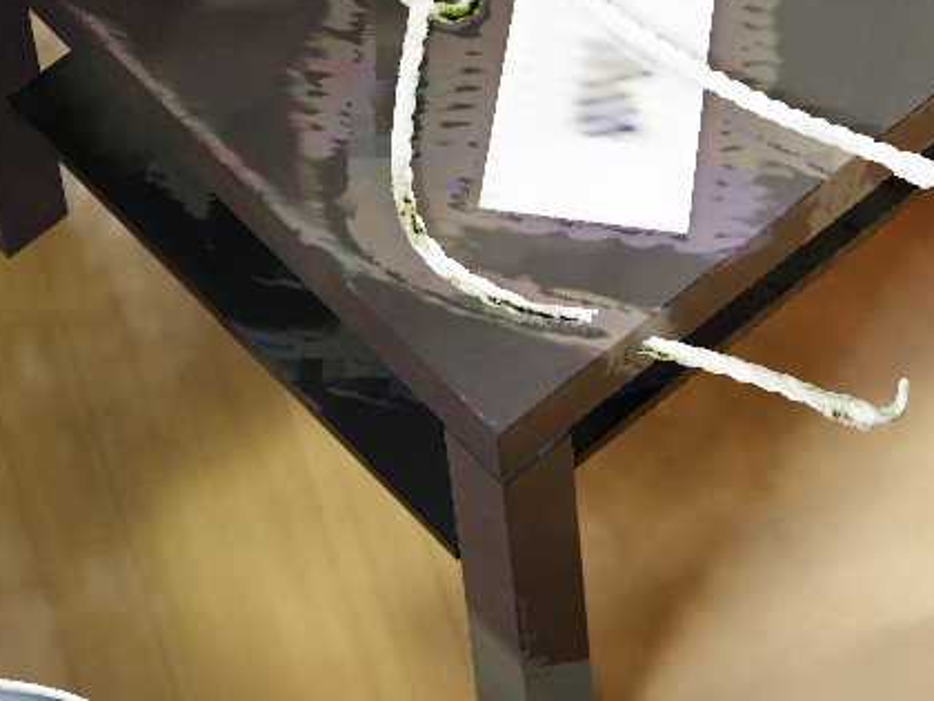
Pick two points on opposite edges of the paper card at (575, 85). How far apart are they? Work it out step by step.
Real size ≈ 11.1 cm
Endpoints: (502, 73), (700, 106)
Apparent size = √((700 − 502)² + (106 − 73)²) = 201 px
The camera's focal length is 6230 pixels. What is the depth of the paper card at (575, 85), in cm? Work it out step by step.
Distance = focal length × real size ÷ apparent size = 6230 × 11.1 ÷ 201 = 344.0 cm
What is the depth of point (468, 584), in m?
3.528
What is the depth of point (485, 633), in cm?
356.0
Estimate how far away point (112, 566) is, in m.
3.790
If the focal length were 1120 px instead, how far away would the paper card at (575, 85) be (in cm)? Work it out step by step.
Distance = focal length × real size ÷ apparent size = 1120 × 11.1 ÷ 201 = 61.9 cm
